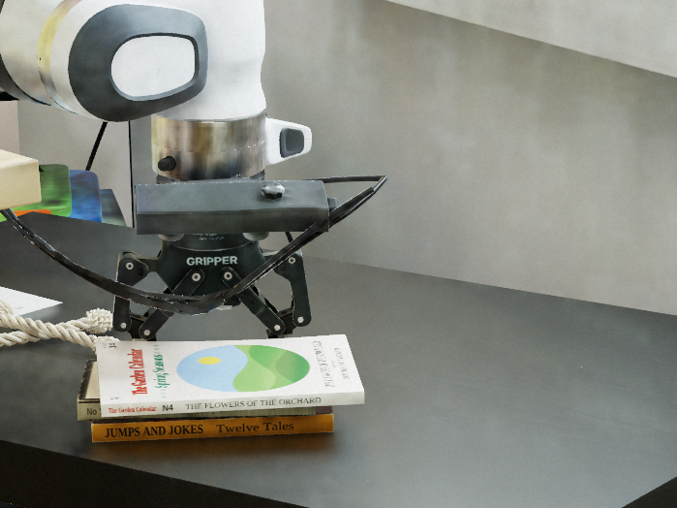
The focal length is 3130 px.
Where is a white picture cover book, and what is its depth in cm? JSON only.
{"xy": [189, 367], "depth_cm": 233.8}
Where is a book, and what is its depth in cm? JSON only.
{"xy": [261, 425], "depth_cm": 231.8}
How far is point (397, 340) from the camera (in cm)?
254.6
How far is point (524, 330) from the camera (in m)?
2.563
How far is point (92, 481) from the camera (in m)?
2.287
